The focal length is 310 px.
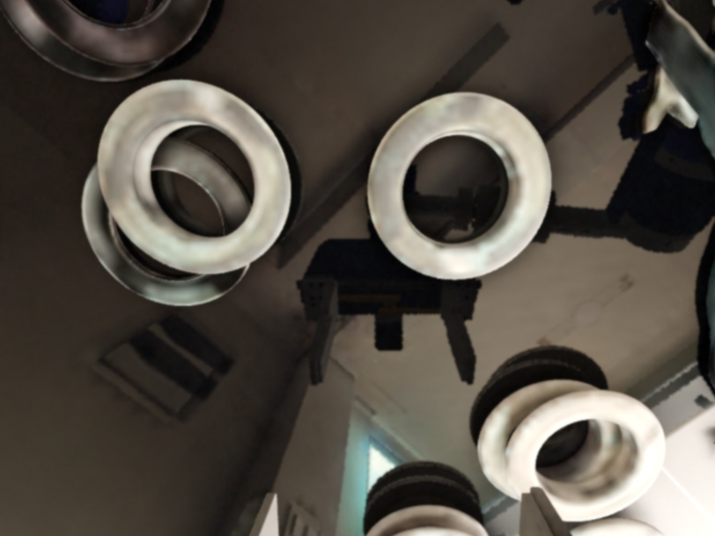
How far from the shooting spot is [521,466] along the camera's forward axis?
5.00 inches

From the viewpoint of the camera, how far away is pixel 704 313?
0.120 meters

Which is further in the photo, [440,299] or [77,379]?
[77,379]

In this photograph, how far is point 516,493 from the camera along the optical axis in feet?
0.434

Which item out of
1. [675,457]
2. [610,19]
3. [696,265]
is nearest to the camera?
[610,19]

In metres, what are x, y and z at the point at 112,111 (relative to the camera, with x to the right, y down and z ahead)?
(-0.087, -0.058, 0.119)

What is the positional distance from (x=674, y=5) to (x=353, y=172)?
123 millimetres

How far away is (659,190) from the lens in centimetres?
10.8

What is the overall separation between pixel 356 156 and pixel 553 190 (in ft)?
0.252

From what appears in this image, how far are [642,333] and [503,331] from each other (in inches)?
2.38

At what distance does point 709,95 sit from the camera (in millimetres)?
95

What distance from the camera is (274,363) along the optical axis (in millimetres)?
145

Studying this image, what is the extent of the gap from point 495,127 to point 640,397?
0.140m

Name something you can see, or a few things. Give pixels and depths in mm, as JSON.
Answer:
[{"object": "white ring", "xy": [519, 468], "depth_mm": 127}]

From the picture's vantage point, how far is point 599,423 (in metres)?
0.129

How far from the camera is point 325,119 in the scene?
0.112 m

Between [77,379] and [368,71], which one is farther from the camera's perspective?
[77,379]

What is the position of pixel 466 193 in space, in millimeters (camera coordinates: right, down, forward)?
(43, -29, 115)
